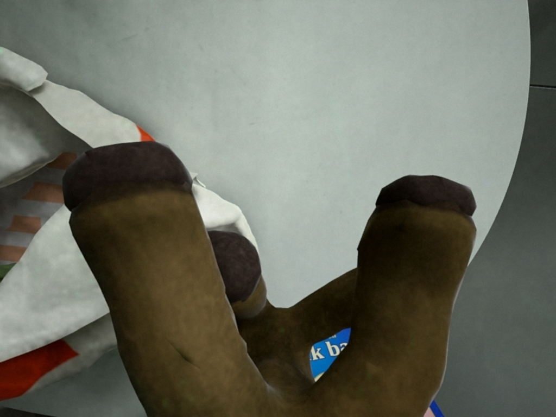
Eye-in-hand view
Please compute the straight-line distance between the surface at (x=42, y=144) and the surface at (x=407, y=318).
~30.1 centimeters
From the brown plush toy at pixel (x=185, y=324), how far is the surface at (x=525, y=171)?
~87.6 centimeters
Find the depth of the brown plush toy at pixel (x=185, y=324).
~5.0 centimeters
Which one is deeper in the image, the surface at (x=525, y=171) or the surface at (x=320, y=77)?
the surface at (x=525, y=171)
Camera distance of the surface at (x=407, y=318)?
~7.2 centimeters
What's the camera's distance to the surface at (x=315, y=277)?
~39.8 centimeters
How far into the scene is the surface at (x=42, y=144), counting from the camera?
~22.8 centimeters
